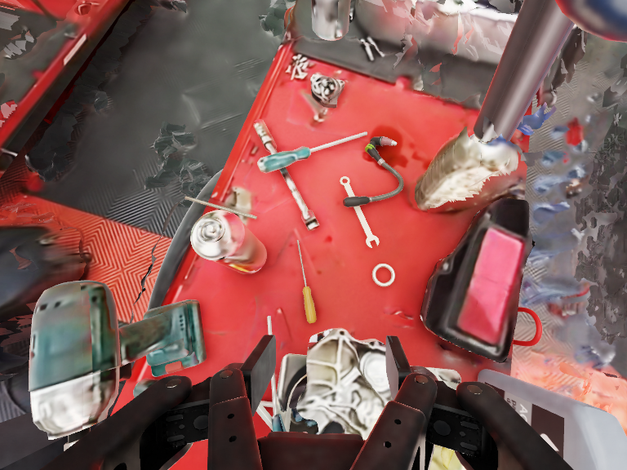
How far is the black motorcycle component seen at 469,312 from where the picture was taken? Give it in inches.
approx. 15.6 in
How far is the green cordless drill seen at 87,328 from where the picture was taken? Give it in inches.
approx. 10.1 in
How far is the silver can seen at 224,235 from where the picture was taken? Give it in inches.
approx. 12.8 in
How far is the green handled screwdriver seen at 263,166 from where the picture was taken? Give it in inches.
approx. 18.6 in
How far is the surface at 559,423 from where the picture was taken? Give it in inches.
approx. 9.8 in
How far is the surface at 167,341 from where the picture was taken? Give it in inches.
approx. 15.1 in
